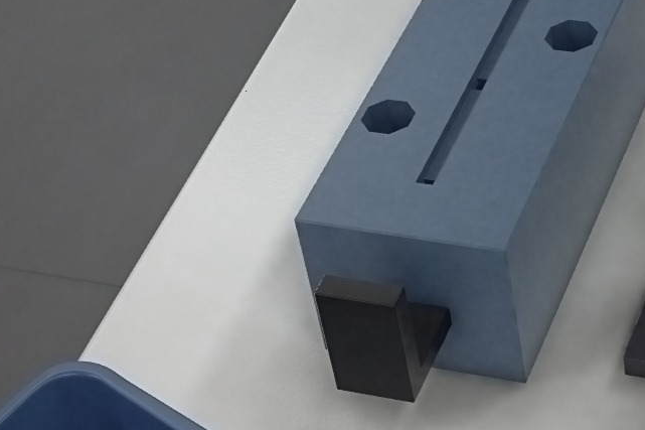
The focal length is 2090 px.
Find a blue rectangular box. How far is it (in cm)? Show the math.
Location: (475, 99)
Edges: (370, 88), (608, 191)
Size in pixels = √((608 − 370)² + (191 − 88)²) = 259 px
True size ≈ 14.1 cm
Depth = focal length × true size / size in pixels = 2090 × 14.1 / 259 = 113.8 cm
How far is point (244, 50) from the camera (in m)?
2.615
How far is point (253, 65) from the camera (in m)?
2.588
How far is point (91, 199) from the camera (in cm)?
243.7
